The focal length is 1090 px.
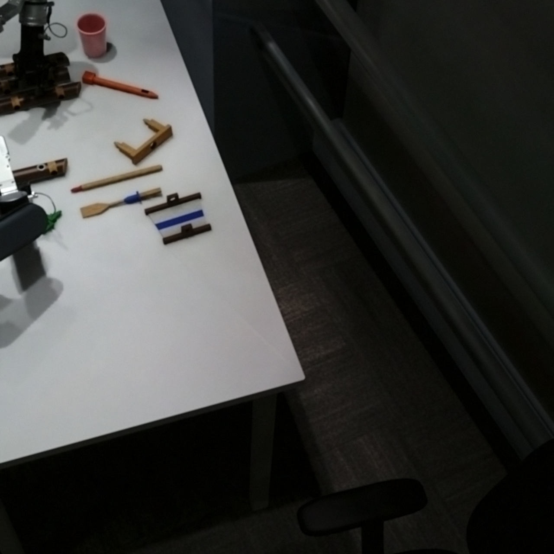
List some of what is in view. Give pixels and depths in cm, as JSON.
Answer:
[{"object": "sail", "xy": [188, 222], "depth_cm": 227.4}, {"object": "log", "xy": [19, 102], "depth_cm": 241.2}, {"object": "wooden bracket", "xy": [126, 149], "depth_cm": 235.5}, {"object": "pink cup", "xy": [94, 29], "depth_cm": 252.5}, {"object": "peg", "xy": [87, 78], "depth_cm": 246.6}, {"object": "mast", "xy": [104, 182], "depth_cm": 231.5}]

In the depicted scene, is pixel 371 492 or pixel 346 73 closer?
pixel 371 492

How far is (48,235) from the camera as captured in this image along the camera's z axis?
2.247 m

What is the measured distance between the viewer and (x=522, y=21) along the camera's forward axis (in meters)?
2.201

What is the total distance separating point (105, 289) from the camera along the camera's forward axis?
217.9cm

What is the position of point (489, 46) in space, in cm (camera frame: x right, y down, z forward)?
(45.7, -49.6, 234.6)

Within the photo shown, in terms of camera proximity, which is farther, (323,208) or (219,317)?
(323,208)

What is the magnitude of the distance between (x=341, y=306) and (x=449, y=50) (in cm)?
84.8

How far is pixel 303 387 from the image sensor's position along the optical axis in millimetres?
2920

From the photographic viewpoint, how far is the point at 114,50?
254.5 cm

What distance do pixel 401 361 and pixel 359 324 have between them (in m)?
0.159

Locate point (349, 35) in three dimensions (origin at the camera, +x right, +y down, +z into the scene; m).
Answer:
(0.150, -0.502, 2.269)

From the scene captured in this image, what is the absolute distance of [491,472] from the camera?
2.804 m

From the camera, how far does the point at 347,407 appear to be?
9.487ft

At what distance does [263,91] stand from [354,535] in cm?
122.6

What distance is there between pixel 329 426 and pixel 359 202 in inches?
27.40

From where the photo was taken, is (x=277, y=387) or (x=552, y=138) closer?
(x=277, y=387)

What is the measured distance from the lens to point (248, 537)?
2685 millimetres
